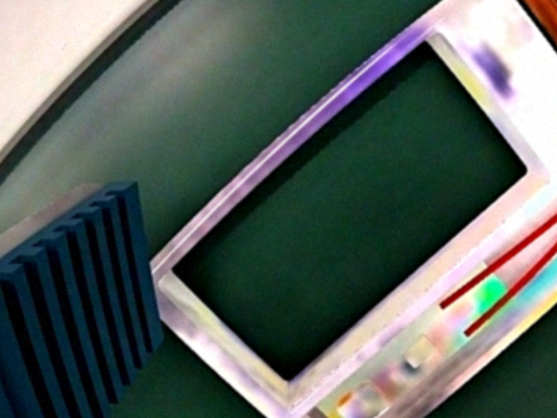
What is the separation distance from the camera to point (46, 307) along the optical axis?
5.8cm

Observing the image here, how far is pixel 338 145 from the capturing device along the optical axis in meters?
0.116

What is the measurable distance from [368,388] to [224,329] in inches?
1.21

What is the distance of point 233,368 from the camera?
10.6 centimetres

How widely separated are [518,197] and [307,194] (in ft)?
0.136

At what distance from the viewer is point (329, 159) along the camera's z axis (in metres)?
0.116

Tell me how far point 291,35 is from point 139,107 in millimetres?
33

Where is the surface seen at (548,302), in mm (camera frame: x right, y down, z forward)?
(51, 17, 103)

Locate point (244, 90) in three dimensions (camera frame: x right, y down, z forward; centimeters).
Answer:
(-0.7, -2.3, 11.5)

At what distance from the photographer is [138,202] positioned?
7.8 cm

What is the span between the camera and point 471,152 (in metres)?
0.116

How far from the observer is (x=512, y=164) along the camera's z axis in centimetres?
11.7

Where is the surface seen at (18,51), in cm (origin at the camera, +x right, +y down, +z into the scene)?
(-5.1, -3.1, 10.6)

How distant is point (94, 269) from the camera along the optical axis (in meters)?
0.069

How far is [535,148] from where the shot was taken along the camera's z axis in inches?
3.88
